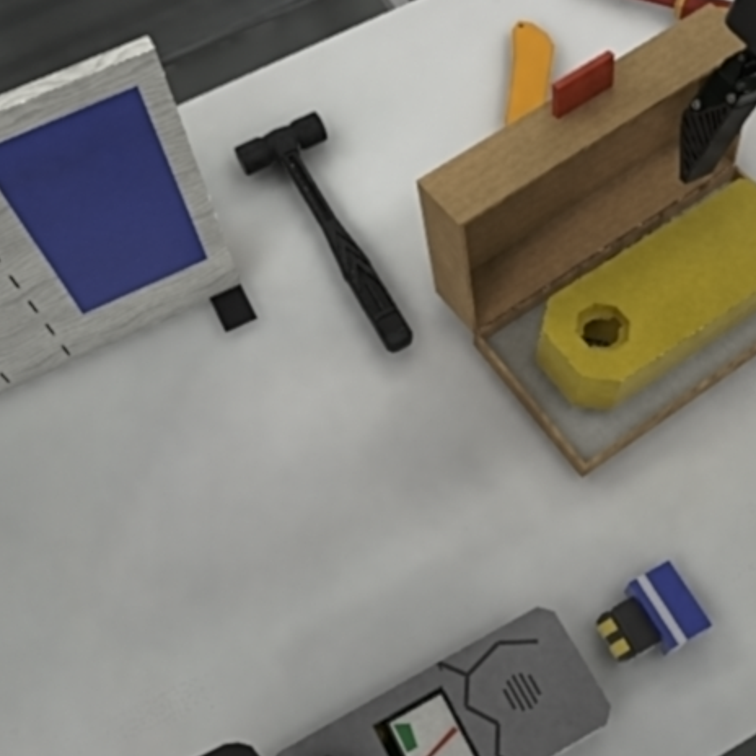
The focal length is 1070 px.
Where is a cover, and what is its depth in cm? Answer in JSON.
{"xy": [558, 377], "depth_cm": 69.5}
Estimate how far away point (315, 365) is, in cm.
73.8
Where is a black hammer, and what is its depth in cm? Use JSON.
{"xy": [359, 274], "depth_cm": 74.6}
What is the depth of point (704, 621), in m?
0.62
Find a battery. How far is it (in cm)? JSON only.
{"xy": [646, 628], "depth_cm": 62.9}
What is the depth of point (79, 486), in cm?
70.8
